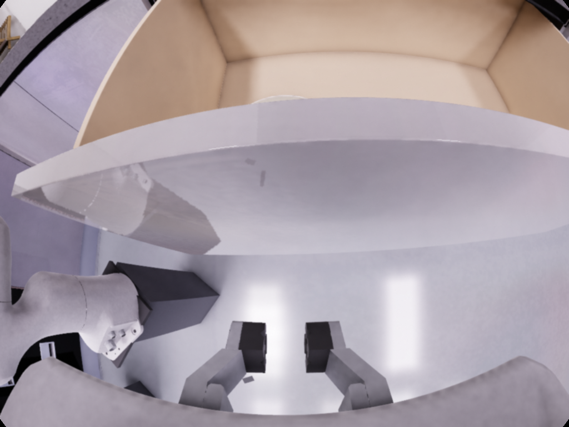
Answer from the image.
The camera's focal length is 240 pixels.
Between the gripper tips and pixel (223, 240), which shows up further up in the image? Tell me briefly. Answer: In the image, pixel (223, 240) appears further up.
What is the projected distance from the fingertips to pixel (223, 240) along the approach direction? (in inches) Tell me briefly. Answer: 6 inches ahead.
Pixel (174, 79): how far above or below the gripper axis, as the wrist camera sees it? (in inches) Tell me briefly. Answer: It's 6 inches up.
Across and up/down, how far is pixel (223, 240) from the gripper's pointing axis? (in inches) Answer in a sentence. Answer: It's 2 inches left and 1 inch down in the gripper's frame.
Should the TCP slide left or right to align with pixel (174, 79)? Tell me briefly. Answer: Left, I think.
